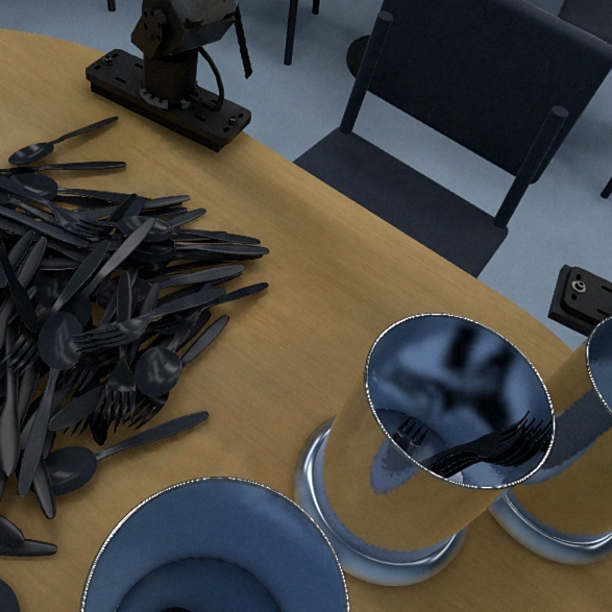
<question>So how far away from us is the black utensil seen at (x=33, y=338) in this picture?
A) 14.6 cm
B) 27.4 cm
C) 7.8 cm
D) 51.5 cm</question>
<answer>D</answer>
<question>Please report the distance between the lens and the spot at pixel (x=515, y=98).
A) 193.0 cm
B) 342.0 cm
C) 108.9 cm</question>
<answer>C</answer>
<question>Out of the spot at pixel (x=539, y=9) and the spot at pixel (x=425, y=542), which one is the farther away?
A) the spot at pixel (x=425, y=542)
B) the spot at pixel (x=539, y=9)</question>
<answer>B</answer>
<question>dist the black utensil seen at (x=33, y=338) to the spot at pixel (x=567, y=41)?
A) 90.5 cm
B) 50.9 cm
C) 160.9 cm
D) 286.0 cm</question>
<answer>A</answer>
